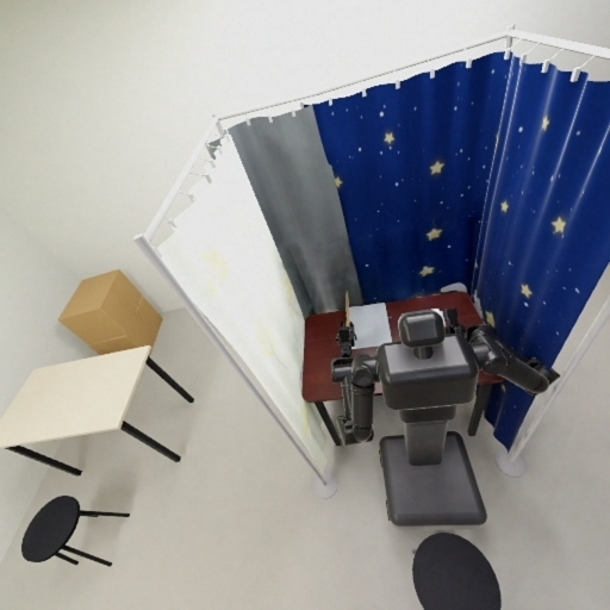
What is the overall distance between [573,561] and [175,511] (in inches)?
89.80

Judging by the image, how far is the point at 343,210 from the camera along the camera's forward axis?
1.516 metres

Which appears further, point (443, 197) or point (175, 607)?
point (175, 607)

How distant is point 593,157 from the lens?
800mm

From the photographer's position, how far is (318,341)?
6.185ft

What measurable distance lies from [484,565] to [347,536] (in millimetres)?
784

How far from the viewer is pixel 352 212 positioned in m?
1.517

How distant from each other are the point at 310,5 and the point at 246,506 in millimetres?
3170

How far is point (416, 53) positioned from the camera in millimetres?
2077

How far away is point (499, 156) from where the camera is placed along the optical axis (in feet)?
3.884

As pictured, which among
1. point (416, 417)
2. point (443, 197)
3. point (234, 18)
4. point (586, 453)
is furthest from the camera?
point (234, 18)

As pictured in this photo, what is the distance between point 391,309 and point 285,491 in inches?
54.08

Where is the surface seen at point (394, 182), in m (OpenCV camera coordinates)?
(0.404, -0.549, 1.407)

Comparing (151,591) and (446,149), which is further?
(151,591)

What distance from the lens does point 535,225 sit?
1062 millimetres

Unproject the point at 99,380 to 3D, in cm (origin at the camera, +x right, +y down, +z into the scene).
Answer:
(-140.4, 51.7, 213.8)

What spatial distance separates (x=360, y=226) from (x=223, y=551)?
6.824ft

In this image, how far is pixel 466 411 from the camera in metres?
2.103

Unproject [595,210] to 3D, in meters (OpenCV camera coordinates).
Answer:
(0.758, -0.248, 0.818)

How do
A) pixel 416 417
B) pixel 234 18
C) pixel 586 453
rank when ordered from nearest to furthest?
pixel 416 417 < pixel 586 453 < pixel 234 18

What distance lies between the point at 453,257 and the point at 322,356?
0.902m

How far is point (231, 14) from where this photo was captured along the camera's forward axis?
191.2 centimetres

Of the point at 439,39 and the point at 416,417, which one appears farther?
the point at 439,39
